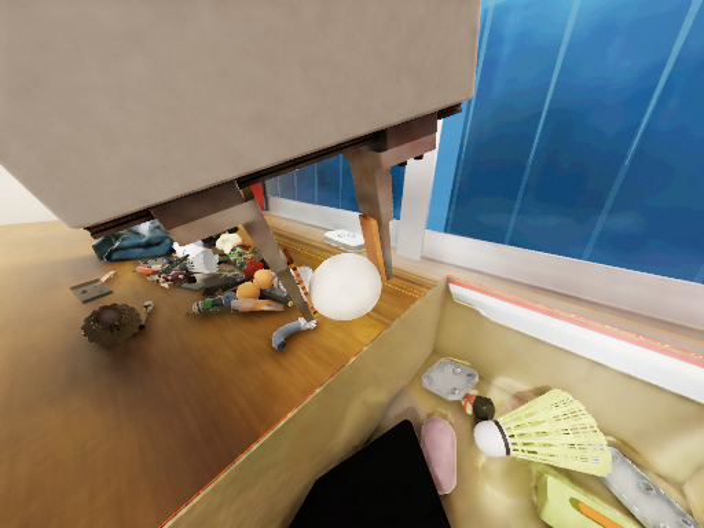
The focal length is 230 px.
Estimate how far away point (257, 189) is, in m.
0.740
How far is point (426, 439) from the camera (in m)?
0.197
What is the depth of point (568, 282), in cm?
27.6
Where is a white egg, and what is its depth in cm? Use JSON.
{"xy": [343, 275], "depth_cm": 11.5}
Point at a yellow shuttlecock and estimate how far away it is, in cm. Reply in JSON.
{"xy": [492, 431], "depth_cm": 20.1}
